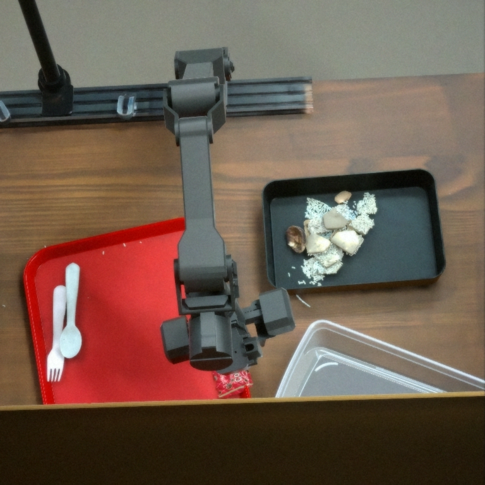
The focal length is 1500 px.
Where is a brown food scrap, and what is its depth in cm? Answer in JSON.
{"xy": [295, 239], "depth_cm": 232.4}
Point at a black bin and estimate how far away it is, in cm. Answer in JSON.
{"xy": [392, 246], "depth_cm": 231.8}
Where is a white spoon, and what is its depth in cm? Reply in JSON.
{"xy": [73, 347], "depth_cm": 227.9}
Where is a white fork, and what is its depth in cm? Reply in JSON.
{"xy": [58, 318], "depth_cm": 229.6}
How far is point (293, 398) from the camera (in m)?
1.378
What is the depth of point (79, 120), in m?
2.437
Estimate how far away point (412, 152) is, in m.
2.388
